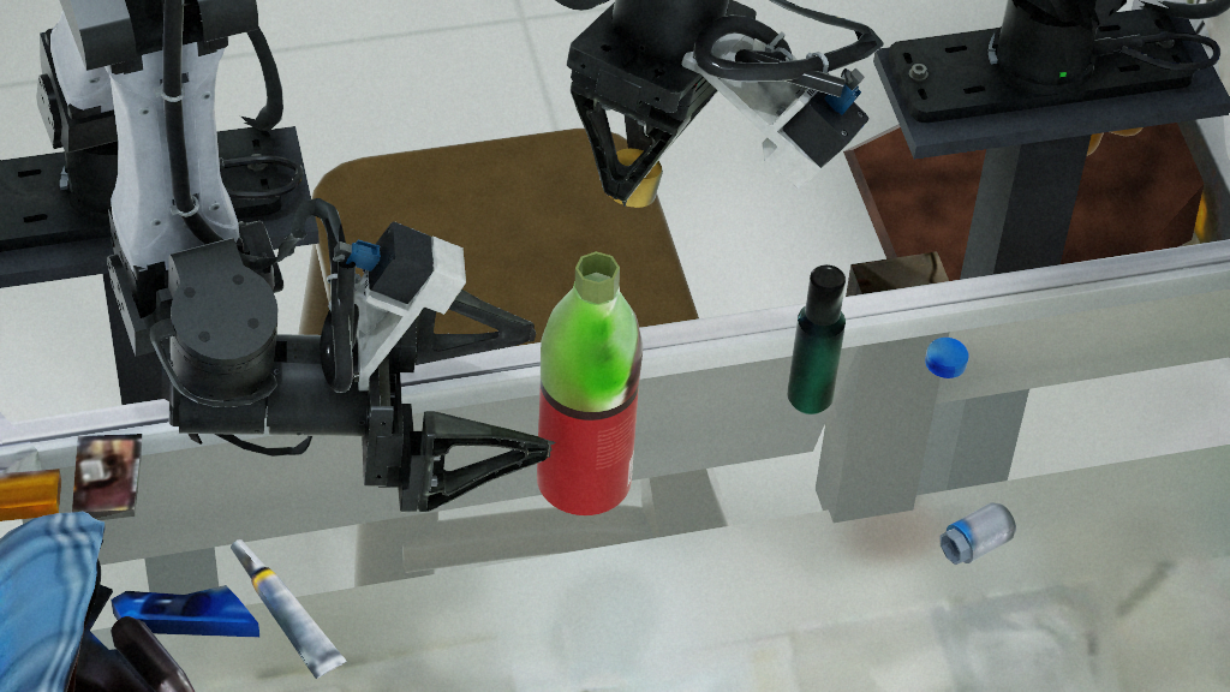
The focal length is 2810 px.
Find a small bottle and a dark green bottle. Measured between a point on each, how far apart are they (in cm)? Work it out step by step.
Small bottle: pixel (967, 546), depth ≈ 162.2 cm
Dark green bottle: pixel (808, 394), depth ≈ 168.8 cm
Gap in the image plane ≈ 12.2 cm
Depth gap = 168.8 − 162.2 = 6.6 cm
Straight-line distance = √(gap in the image plane² + depth gap²) = √(12.2² + 6.6²) = 13.9 cm
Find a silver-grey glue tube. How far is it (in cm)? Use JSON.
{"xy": [299, 628], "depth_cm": 156.6}
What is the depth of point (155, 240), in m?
1.54
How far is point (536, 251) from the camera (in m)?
2.23
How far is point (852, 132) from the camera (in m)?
1.43
